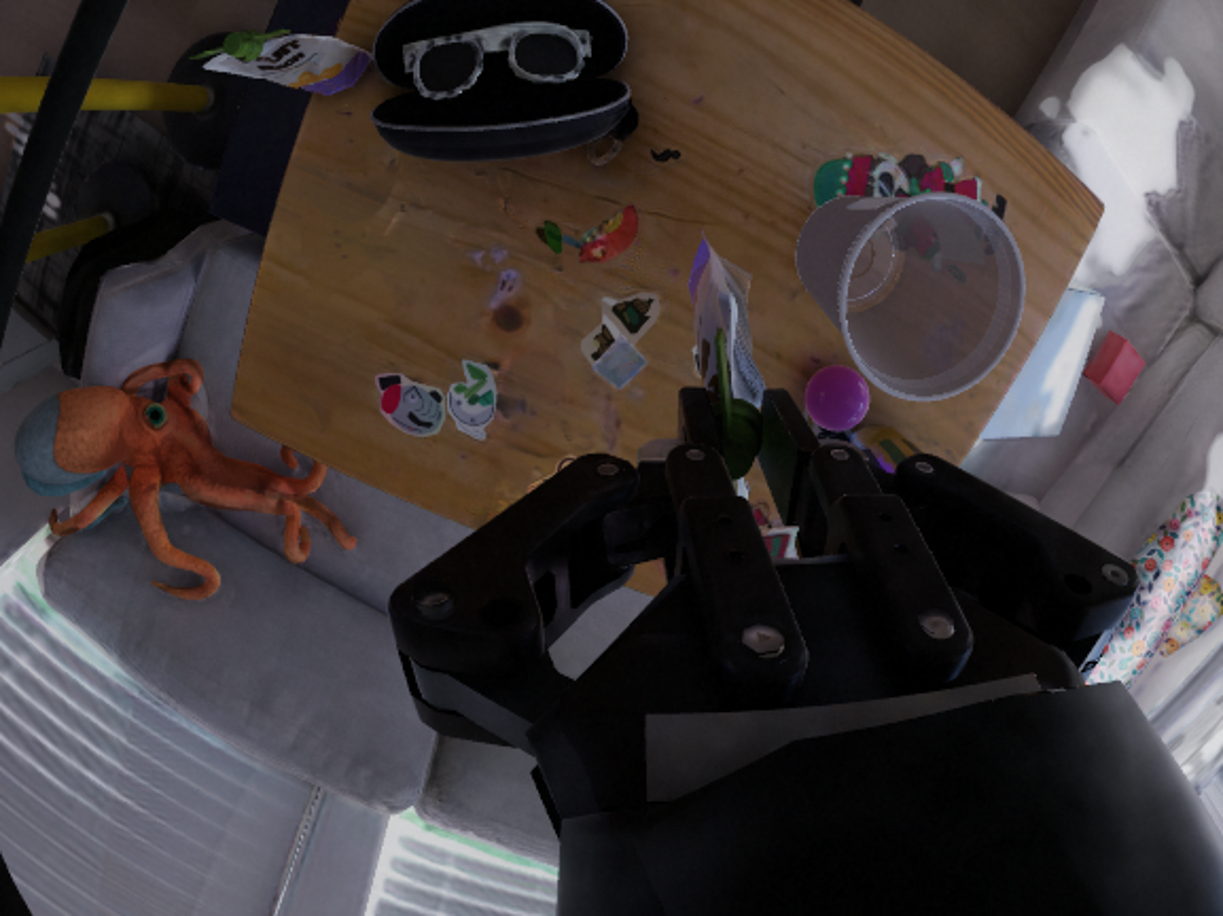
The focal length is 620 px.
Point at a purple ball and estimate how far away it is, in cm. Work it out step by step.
Position in the image: (838, 403)
Edges: (837, 364), (837, 430)
Apparent span = 430 - 364 = 66 px
Physical span: about 4.7 cm
Distance from the camera = focal length * physical span / apparent span = 620 * 4.7 / 66 = 44.2 cm
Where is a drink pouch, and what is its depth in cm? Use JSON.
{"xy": [321, 71], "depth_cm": 33.1}
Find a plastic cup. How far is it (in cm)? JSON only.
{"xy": [959, 240], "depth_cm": 33.9}
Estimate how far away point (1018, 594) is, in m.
0.109
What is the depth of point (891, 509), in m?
0.100
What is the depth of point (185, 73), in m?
1.107
